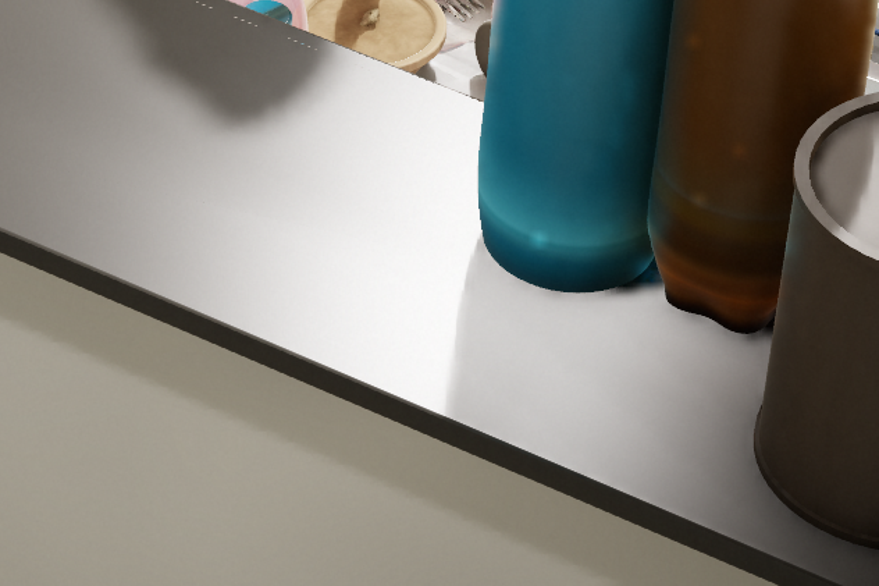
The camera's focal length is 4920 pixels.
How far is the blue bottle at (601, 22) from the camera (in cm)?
252.9
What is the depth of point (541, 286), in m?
2.543
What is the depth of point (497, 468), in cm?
258.4
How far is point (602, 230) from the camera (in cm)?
250.9
